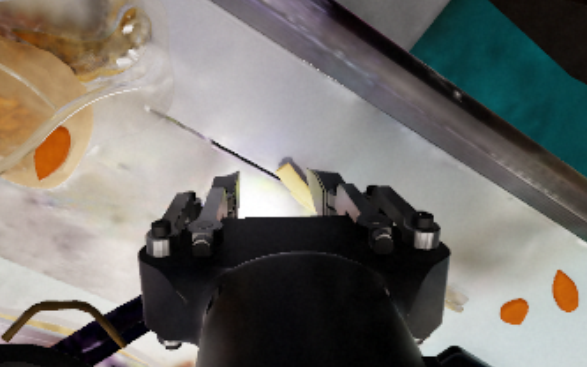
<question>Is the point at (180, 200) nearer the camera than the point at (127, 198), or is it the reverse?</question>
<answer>The point at (180, 200)</answer>
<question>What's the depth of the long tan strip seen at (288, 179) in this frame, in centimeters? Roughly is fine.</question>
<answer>29 centimeters</answer>
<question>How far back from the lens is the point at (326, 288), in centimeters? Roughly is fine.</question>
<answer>8 centimeters</answer>
